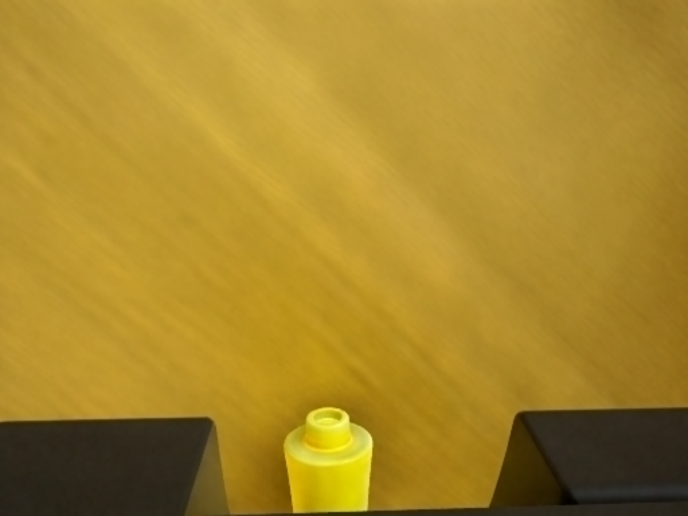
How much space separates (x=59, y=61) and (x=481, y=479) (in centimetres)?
13.7

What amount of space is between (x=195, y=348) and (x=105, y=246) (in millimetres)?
31

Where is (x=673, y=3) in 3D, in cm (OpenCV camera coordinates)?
(7.2, -5.6, 13.9)

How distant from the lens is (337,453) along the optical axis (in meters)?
0.130

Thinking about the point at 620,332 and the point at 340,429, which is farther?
the point at 620,332

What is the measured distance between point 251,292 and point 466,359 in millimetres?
53

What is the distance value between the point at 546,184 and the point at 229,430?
94 millimetres

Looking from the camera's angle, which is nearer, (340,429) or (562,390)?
(340,429)

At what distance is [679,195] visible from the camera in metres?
0.148

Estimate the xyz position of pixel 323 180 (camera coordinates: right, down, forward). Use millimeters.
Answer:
(-5, -17, 141)

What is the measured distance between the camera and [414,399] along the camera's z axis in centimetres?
15.3

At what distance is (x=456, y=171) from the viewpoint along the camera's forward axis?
0.469 feet

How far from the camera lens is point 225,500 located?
0.056 meters

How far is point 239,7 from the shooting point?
13.3 centimetres

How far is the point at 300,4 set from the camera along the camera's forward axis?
13.4cm

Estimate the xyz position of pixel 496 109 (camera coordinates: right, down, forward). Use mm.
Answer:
(34, -33, 141)

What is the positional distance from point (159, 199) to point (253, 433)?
0.059 m

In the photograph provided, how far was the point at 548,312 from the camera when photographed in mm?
151

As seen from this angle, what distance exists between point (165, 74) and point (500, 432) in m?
0.114

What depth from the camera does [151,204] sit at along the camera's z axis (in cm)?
14.0
